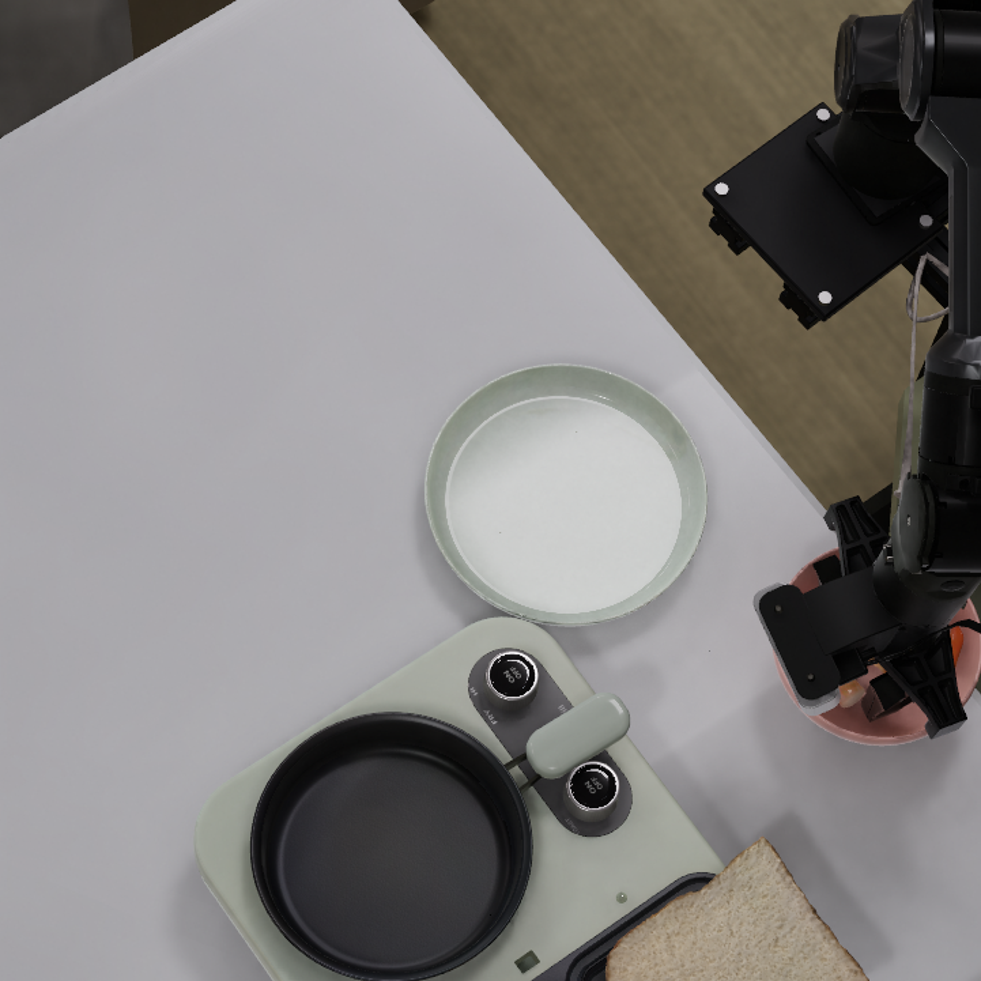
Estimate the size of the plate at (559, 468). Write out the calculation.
Physical span: about 18.1 cm
Edge pixels: (424, 494), (707, 494)
Span in the image = 707 - 424 = 283 px
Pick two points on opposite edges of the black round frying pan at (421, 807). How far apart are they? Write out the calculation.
Physical span: about 15.1 cm
Edge pixels: (434, 718), (455, 968)
Span in the image = sqrt((455 - 434)^2 + (968 - 718)^2) = 251 px
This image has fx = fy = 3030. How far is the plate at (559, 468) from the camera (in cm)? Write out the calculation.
Depth = focal length * physical span / span in the image = 3030 * 18.1 / 283 = 193.8 cm
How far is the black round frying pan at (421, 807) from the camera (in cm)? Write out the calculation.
Depth = focal length * physical span / span in the image = 3030 * 15.1 / 251 = 182.3 cm
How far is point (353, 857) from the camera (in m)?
1.792
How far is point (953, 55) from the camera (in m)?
1.637
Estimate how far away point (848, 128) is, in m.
2.002
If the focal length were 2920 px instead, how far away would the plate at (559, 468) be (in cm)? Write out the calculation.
Depth = focal length * physical span / span in the image = 2920 * 18.1 / 283 = 186.8 cm
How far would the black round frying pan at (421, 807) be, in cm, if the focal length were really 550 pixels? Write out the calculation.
Depth = focal length * physical span / span in the image = 550 * 15.1 / 251 = 33.1 cm
